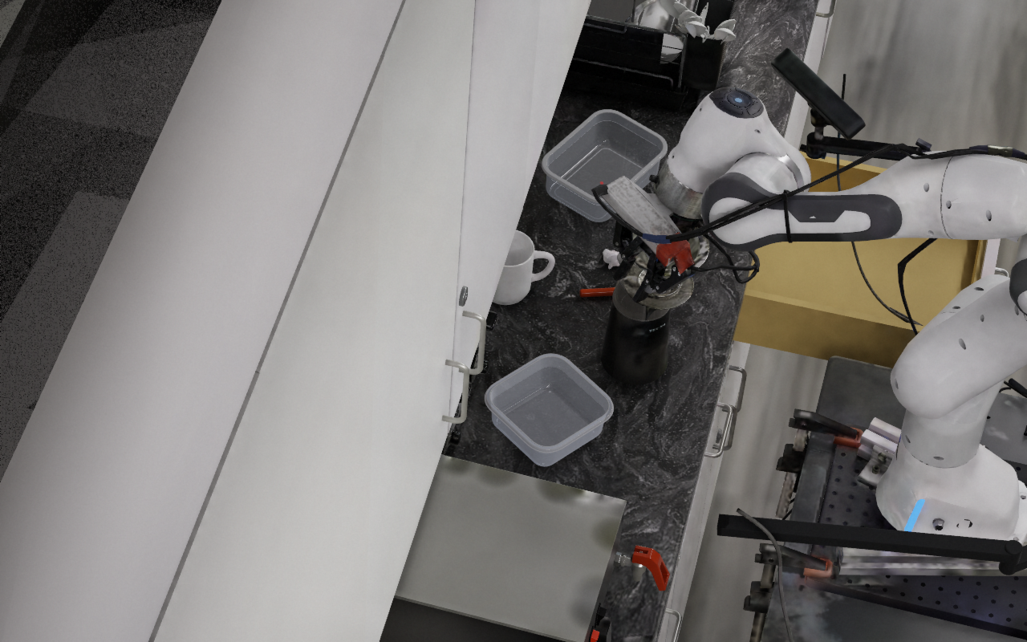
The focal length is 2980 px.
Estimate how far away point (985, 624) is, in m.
4.208
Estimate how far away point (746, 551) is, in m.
5.257
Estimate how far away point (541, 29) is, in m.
3.728
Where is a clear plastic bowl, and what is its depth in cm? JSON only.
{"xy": [555, 431], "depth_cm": 427.1}
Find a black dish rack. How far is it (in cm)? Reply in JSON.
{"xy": [592, 71], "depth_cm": 476.6}
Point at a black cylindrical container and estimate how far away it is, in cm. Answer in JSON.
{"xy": [631, 350], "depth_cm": 428.9}
